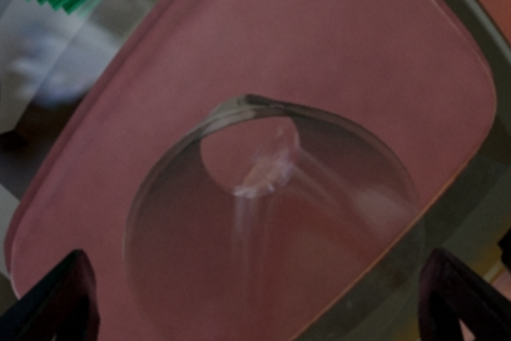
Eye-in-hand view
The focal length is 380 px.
The Euclidean distance from the gripper fingertips to the clear drinking glass at (273, 268) is 3.0 cm.
The distance from the fingertips to the spot at (45, 174) is 20.5 cm.
